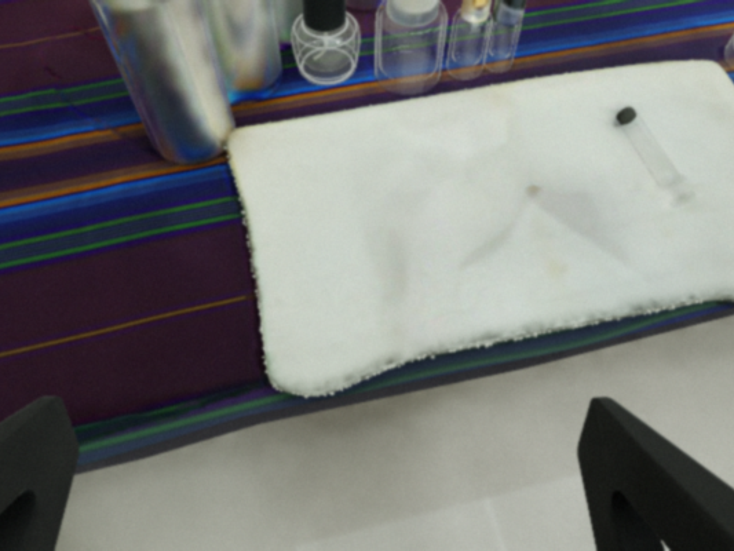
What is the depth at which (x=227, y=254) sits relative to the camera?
13.87 inches

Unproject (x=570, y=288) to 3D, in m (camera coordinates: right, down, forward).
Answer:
(0.108, 0.007, 0.333)

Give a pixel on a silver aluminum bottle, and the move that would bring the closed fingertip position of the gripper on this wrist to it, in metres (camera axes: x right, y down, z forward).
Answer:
(196,97), offset (-0.088, -0.124, 0.237)

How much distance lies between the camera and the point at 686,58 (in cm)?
43.7

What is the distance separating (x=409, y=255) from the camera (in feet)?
1.124

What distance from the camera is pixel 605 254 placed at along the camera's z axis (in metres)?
0.344

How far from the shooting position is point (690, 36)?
17.68 inches

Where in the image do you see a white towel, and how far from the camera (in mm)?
(402, 223), 354 mm

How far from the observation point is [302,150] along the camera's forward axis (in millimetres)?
381

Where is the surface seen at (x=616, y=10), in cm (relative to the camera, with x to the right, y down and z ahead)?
(18.5, -19.6, 46.4)

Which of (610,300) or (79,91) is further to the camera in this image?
(79,91)

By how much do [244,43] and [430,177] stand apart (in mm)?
138

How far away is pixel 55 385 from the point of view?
0.312m

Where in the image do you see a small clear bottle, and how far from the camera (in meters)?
[504,43], 0.406 meters

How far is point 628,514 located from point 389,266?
24.7 centimetres

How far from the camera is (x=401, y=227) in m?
0.352

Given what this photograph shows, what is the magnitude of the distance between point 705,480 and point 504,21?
36.8cm

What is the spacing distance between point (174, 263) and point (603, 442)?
291mm

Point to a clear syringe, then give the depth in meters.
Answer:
(639, 135), 0.374 meters

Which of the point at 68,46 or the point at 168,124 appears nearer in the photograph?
the point at 168,124

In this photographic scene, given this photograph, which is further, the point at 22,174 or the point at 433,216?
the point at 22,174
